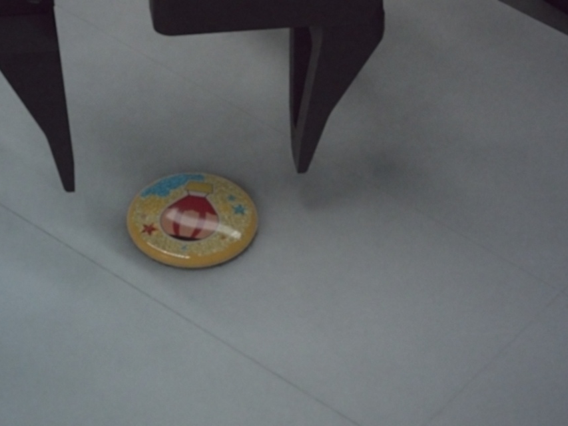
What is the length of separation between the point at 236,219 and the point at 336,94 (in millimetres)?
69

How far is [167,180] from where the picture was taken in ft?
2.734

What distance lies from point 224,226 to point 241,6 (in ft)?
0.336

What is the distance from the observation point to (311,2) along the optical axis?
2.437 feet

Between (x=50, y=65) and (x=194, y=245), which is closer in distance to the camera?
(x=50, y=65)

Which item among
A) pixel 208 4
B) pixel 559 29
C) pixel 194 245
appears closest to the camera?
pixel 208 4

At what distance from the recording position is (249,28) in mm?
743

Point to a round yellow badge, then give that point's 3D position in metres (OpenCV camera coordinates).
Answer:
(214, 213), at (-0.023, 0.000, 0.821)

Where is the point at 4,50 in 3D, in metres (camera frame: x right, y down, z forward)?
(-0.085, -0.049, 0.737)

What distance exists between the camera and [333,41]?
2.460 ft

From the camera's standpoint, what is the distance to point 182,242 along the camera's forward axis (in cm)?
81.1

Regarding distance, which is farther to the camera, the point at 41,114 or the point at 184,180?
the point at 184,180

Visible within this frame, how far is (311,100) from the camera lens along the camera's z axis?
2.542ft

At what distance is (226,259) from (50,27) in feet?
0.362

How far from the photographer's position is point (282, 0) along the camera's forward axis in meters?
0.741

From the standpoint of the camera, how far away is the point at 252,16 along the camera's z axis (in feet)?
2.433

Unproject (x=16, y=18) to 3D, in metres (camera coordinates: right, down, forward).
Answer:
(-0.083, -0.060, 0.751)
